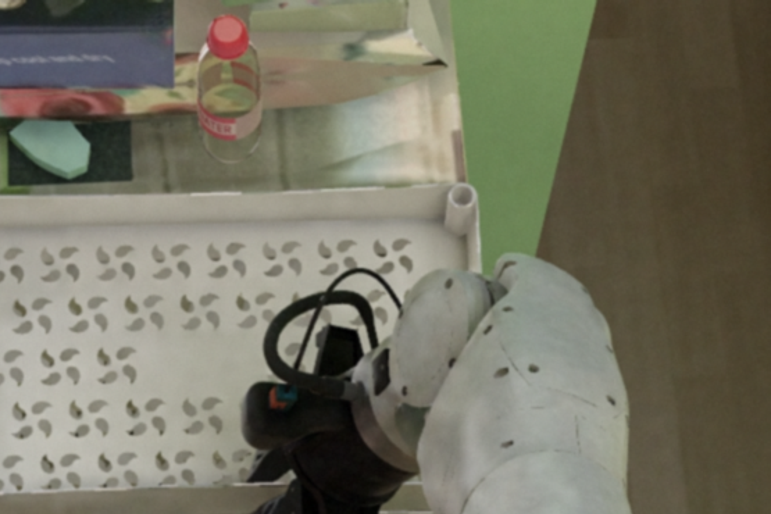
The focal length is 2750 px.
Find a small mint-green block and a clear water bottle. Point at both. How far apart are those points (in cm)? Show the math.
Small mint-green block: at (42, 143), depth ≈ 181.1 cm
Clear water bottle: at (232, 142), depth ≈ 178.7 cm
Difference across the image ≈ 12.6 cm
Depth difference = 181.1 - 178.7 = 2.4 cm
Distance = √(difference across the image² + depth difference²) = √(12.6² + 2.4²) = 12.8 cm
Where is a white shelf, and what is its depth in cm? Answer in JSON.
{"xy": [81, 227], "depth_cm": 176.0}
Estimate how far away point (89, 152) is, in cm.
181.9
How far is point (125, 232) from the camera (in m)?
1.759
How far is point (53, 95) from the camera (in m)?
1.794
